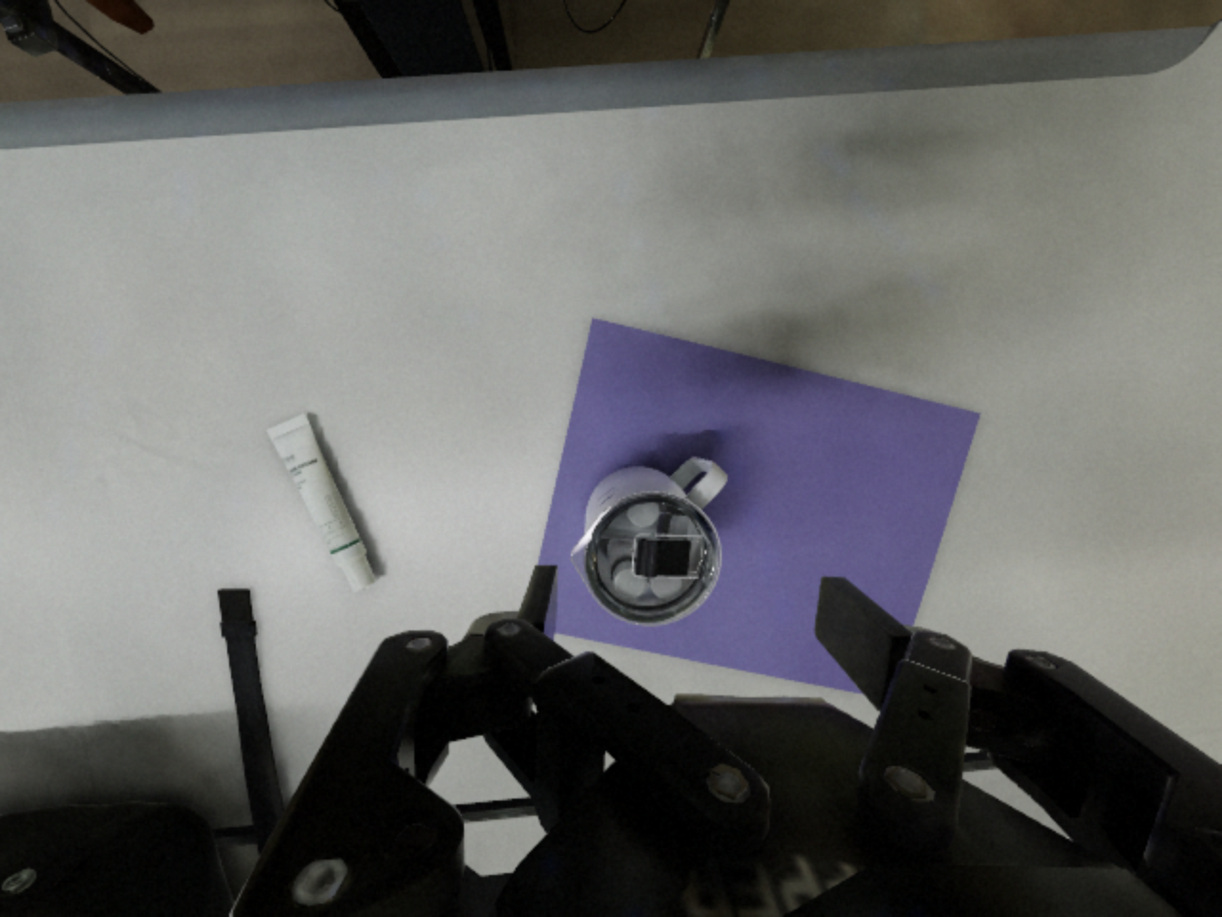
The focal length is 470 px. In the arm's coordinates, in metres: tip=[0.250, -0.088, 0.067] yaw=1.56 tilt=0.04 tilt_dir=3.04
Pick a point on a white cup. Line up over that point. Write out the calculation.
White cup: pixel (634, 480)
Going straight down, the gripper lands at: (644, 502)
Gap right in the picture ≈ -0.002 m
Gap up in the picture ≈ 0.005 m
Picture right, in the arm's axes = (cos(yaw), sin(yaw)) = (cos(1.56), sin(1.56)) = (0.011, 1.000)
Picture up, in the arm's axes = (-sin(yaw), cos(yaw)) = (-1.000, 0.011)
Move = gap right × picture right + gap up × picture up = -0.002 × (0.011, 1.000) + 0.005 × (-1.000, 0.011) = (-0.005, -0.002) m
New position = tip + move = (0.250, -0.088) + (-0.005, -0.002) = (0.245, -0.090) m
Length of the move = √((-0.005)² + (-0.002)²) = 0.005 m
Already lined up (within 0.02 m)? 0.005 < 0.02, so yes
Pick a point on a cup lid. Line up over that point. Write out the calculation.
Cup lid: pixel (642, 587)
Going straight down, the gripper lands at: (644, 502)
Gap right in the picture ≈ 0.003 m
Gap up in the picture ≈ -0.057 m
Picture right, in the arm's axes = (cos(yaw), sin(yaw)) = (cos(1.56), sin(1.56)) = (0.011, 1.000)
Picture up, in the arm's axes = (-sin(yaw), cos(yaw)) = (-1.000, 0.011)
Move = gap right × picture right + gap up × picture up = 0.003 × (0.011, 1.000) + (-0.057) × (-1.000, 0.011) = (0.057, 0.002) m
New position = tip + move = (0.250, -0.088) + (0.057, 0.002) = (0.307, -0.086) m
Length of the move = √(0.057² + 0.002²) = 0.057 m
Already lined up (within 0.02 m)? 0.057 ≥ 0.02, so no
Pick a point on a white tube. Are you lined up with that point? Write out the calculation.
White tube: pixel (321, 501)
Going straight down, the gripper lands at: (644, 502)
Gap right in the picture ≈ -0.238 m
Gap up in the picture ≈ -0.029 m
Picture right, in the arm's axes = (cos(yaw), sin(yaw)) = (cos(1.56), sin(1.56)) = (0.011, 1.000)
Picture up, in the arm's axes = (-sin(yaw), cos(yaw)) = (-1.000, 0.011)
Move = gap right × picture right + gap up × picture up = -0.238 × (0.011, 1.000) + (-0.029) × (-1.000, 0.011) = (0.026, -0.238) m
New position = tip + move = (0.250, -0.088) + (0.026, -0.238) = (0.276, -0.326) m
Length of the move = √(0.026² + (-0.238)²) = 0.239 m
Lined up (within 0.02 m)? 0.239 ≥ 0.02, so no
